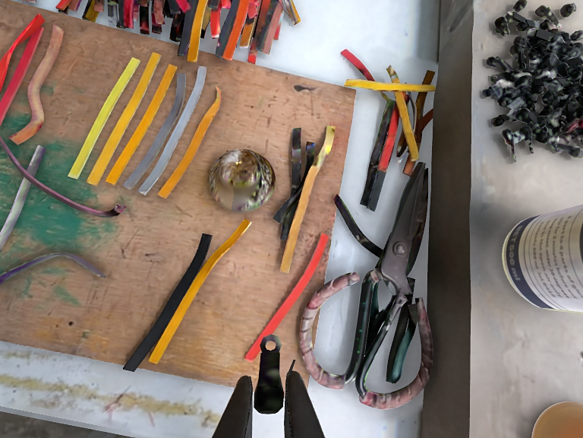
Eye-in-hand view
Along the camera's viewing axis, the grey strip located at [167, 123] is 27.3 cm out.
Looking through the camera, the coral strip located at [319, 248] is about 25.9 cm away.
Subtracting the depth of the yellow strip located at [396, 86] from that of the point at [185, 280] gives -4.7 cm.
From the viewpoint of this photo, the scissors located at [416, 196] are 27.9 cm away.
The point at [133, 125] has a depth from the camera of 27.2 cm.
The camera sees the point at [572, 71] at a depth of 24.1 cm.
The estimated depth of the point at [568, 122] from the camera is 23.7 cm.
